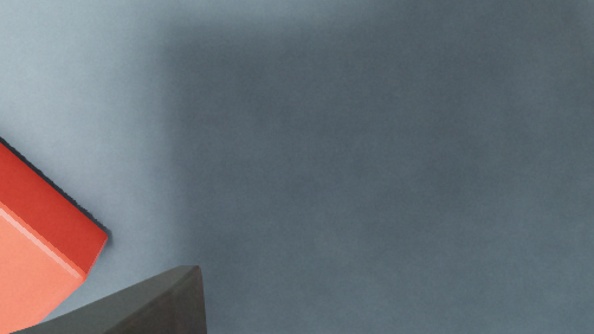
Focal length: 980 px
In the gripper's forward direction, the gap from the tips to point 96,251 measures 4.2 centimetres.
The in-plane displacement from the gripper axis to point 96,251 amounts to 5.2 centimetres to the left and 1.5 centimetres down.
